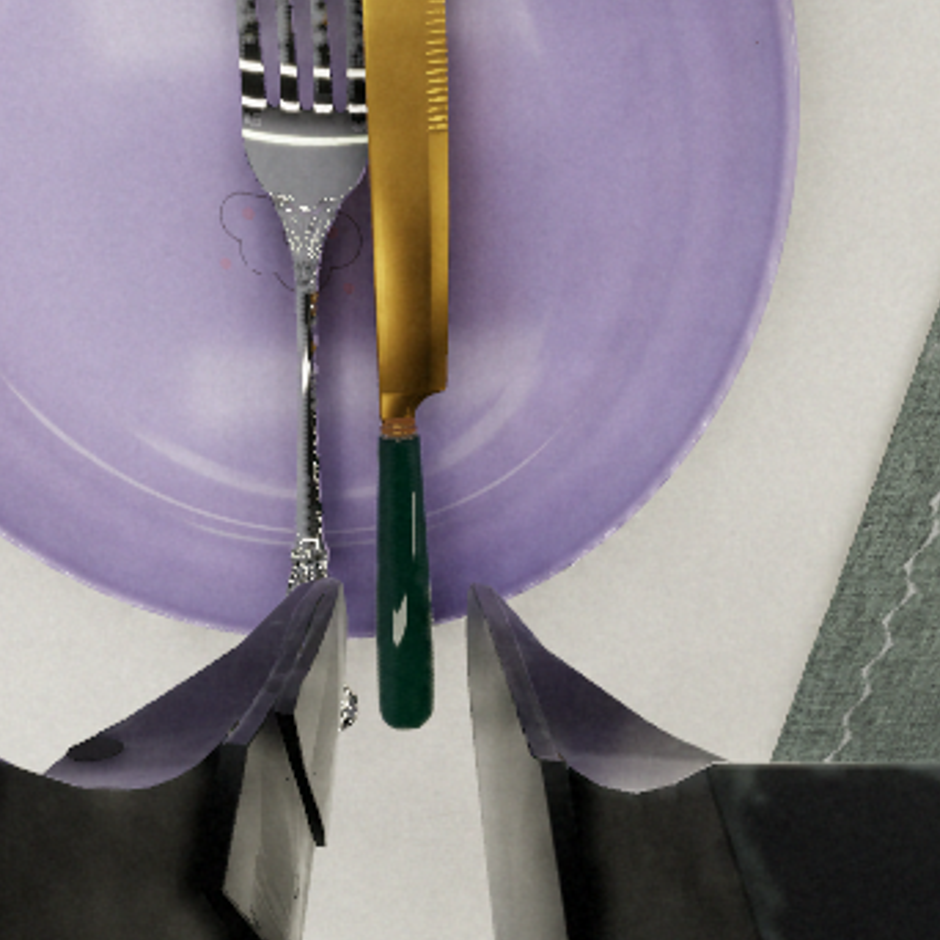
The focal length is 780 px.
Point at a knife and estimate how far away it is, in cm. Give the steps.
Position in the image: (402, 210)
Edges: (376, 325), (447, 324)
Size in the image = √((447 − 376)² + (325 − 324)²) = 71 px
Real size ≈ 1.5 cm
Distance = focal length × real size ÷ size in the image = 780 × 1.5 ÷ 71 = 16.5 cm
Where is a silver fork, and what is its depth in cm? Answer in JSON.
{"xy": [311, 166], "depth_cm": 16.2}
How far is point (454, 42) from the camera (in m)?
0.153
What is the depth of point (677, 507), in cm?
22.3
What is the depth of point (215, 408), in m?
0.200
